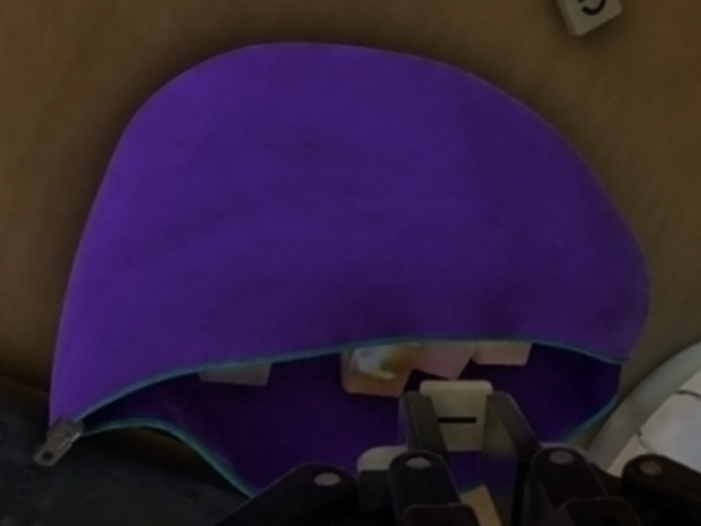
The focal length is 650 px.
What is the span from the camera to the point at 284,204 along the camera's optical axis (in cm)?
13.0

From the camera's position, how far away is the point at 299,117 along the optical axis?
0.132 metres

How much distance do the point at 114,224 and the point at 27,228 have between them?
38mm

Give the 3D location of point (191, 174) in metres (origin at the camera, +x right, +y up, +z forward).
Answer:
(-0.031, 0.018, 0.127)

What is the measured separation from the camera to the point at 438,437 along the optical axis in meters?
0.139

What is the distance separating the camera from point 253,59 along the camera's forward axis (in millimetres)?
136

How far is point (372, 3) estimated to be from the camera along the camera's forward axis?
155mm

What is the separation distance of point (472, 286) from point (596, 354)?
5.5cm

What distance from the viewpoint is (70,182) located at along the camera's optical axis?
0.148 m

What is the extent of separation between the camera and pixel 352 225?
13.2cm

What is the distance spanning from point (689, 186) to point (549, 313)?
0.349 feet

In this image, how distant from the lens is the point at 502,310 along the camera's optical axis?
0.481 ft

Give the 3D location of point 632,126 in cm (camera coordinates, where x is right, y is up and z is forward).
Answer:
(9.1, 4.6, 19.7)

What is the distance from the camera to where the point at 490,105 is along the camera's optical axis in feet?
0.502

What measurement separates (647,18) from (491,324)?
0.115 metres

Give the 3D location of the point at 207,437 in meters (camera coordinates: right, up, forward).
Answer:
(-0.037, -0.044, 0.160)
